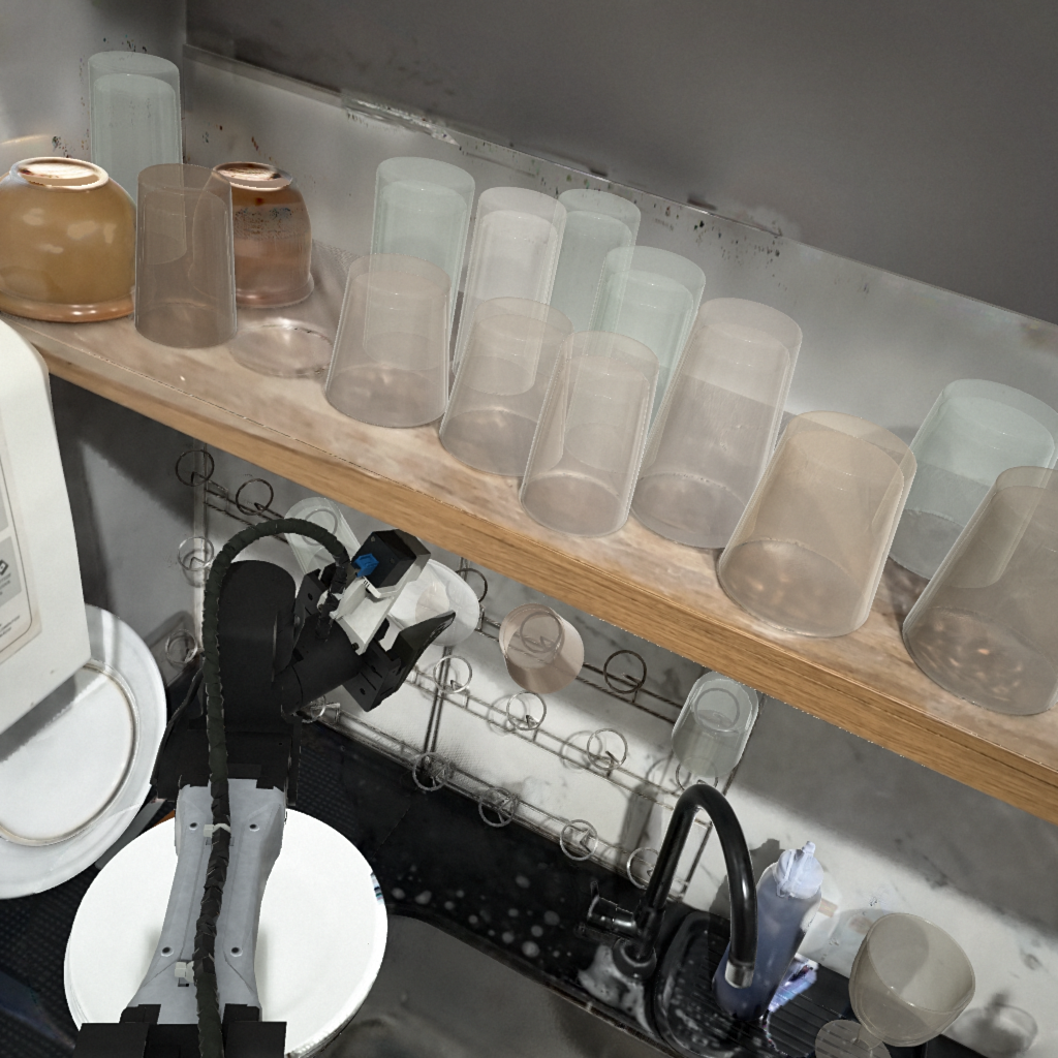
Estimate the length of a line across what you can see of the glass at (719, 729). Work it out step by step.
True span ≈ 6.0 cm
Edge pixels: (680, 712), (746, 742)
Span in pixels = √((746 − 680)² + (742 − 712)²) = 72 px
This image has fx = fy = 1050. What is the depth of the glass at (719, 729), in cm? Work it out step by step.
Distance from the camera = focal length × true span ÷ span in pixels = 1050 × 6.0 ÷ 72 = 87.5 cm
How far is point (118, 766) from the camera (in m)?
1.041
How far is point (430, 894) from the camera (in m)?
1.092
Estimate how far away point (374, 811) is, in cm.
116.0
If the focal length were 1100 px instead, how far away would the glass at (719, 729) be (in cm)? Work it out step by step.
Distance from the camera = focal length × true span ÷ span in pixels = 1100 × 6.0 ÷ 72 = 91.7 cm
